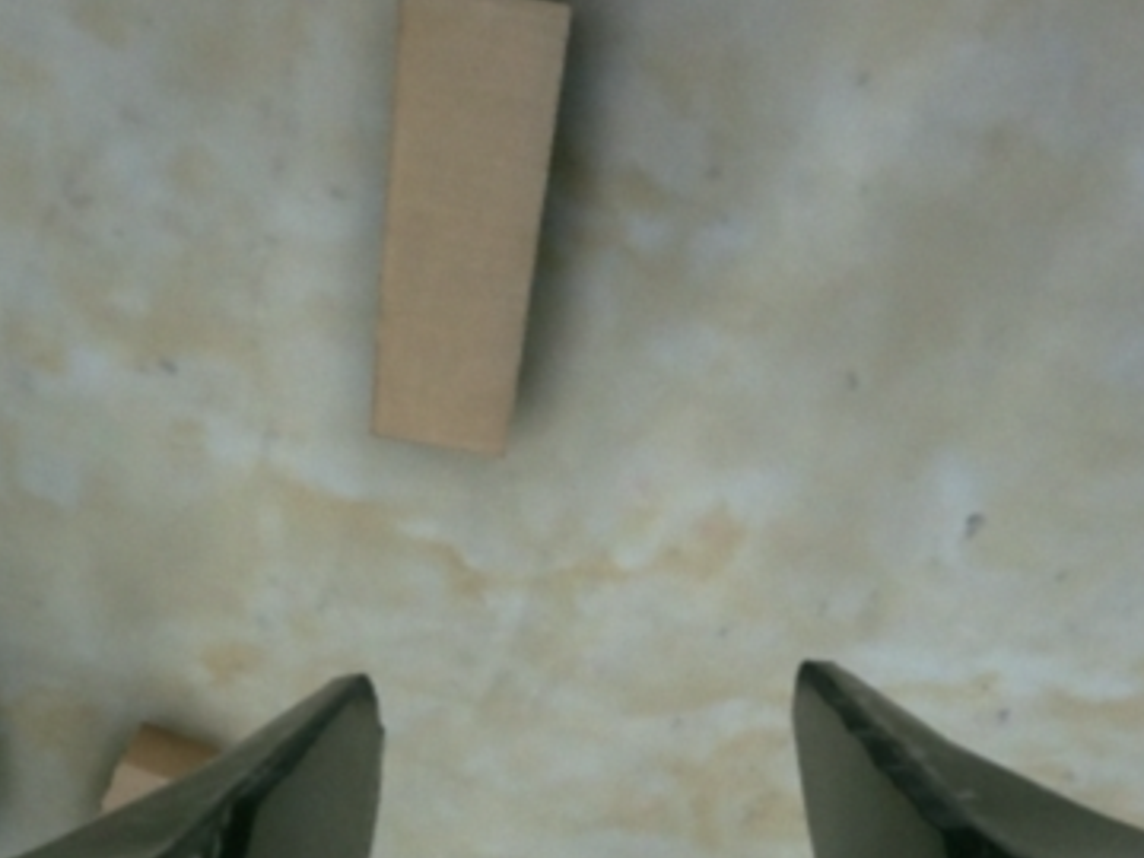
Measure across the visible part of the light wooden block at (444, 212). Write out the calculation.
Physical size ≈ 2.6 cm
Edges: (384, 204), (539, 226)
Size in pixels = sqrt((539 - 384)^2 + (226 - 204)^2) = 157 px
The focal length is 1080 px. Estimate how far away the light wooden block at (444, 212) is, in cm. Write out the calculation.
Distance from the camera = focal length * physical size / size in pixels = 1080 * 2.6 / 157 = 17.9 cm
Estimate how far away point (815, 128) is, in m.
0.19
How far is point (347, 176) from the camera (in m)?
0.19
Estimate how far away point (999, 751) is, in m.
0.27
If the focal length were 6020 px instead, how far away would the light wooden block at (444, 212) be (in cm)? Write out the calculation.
Distance from the camera = focal length * physical size / size in pixels = 6020 * 2.6 / 157 = 99.7 cm
